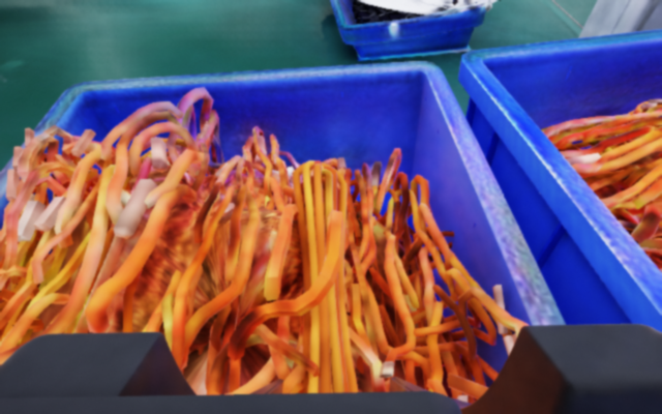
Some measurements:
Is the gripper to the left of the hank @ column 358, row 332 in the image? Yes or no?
Yes.
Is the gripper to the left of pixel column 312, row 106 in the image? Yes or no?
No.
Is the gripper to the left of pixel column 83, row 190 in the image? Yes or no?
No.
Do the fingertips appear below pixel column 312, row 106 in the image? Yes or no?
Yes.
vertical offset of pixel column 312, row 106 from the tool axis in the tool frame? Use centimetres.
It's 8.3 cm up.
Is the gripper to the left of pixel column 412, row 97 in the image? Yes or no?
Yes.
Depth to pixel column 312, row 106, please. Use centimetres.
Close to 32.6 cm.
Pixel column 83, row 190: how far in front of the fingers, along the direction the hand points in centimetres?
9.0 cm more.
